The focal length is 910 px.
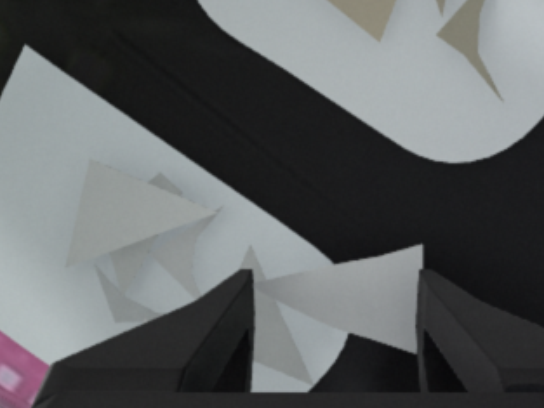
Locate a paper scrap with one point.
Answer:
[362,304]

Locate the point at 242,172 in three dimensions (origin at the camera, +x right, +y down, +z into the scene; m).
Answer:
(-0.007, -0.008, 0.226)

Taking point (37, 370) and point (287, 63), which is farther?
point (37, 370)

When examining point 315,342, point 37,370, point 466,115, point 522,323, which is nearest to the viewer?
point 522,323

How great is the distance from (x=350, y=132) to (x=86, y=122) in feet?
0.217

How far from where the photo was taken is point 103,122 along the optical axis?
0.228m

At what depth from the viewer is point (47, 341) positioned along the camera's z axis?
266 mm

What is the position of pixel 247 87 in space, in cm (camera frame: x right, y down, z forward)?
(-0.6, -2.7, 21.5)

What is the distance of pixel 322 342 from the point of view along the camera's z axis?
0.241 metres

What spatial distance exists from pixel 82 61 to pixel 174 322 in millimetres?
97

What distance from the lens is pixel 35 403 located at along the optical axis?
12.0 cm

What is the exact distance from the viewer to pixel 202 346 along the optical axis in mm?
134

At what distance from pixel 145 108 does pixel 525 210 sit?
0.094 metres

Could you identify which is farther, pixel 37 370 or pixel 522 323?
pixel 37 370

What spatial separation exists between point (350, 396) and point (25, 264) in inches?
6.27

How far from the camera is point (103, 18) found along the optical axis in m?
0.216

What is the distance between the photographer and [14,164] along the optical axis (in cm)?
24.0

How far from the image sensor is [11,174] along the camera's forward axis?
0.795 feet
